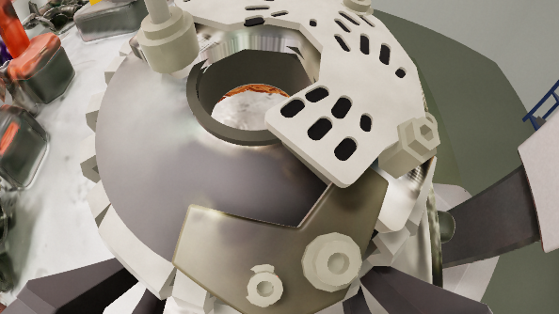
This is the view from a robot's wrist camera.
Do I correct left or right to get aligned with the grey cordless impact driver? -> From what I can see, left.
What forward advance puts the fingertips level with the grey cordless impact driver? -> Around 0.9 in forward.
